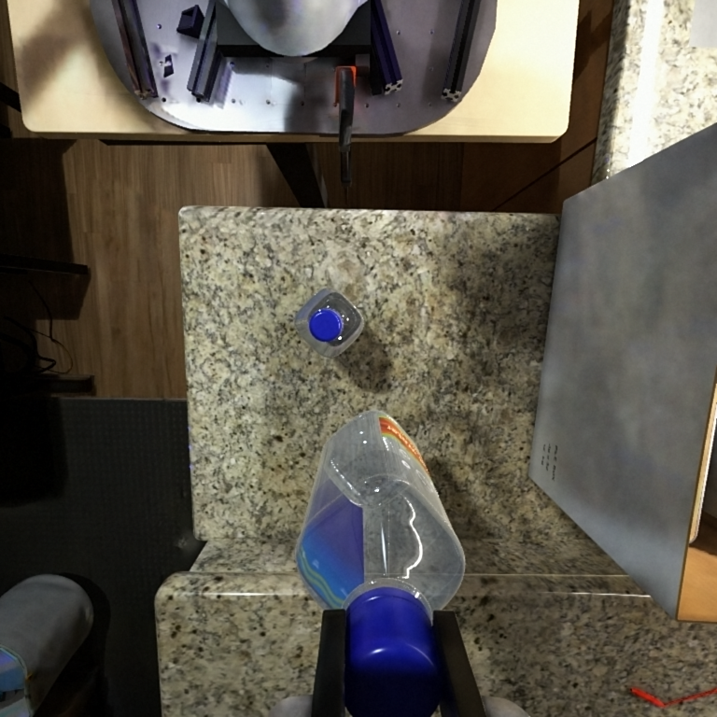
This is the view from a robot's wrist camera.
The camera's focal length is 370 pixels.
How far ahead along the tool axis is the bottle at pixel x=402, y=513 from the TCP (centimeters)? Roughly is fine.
Around 3 centimeters forward.
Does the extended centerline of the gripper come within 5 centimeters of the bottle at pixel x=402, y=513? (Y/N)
Y
